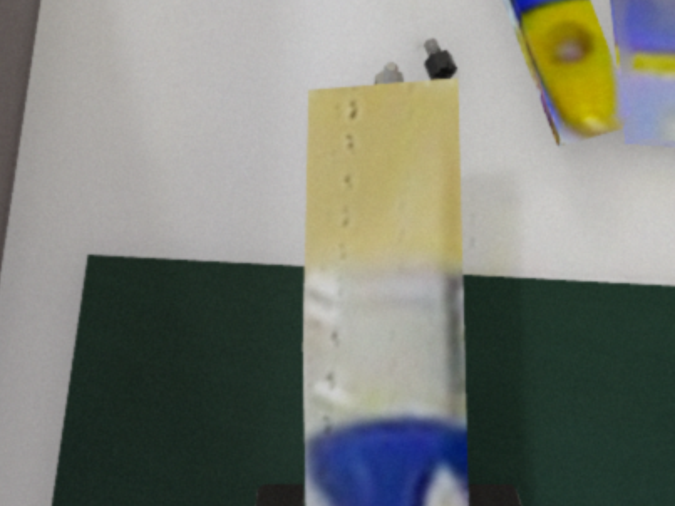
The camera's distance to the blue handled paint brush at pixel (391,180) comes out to 206 mm.
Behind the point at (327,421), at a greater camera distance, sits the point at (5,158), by 70 mm.
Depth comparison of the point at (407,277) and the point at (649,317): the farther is the point at (649,317).
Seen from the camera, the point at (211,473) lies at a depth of 231 mm.
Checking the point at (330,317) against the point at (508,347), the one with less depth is the point at (330,317).
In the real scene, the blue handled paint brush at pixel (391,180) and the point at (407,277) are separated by 20 mm, point to point.
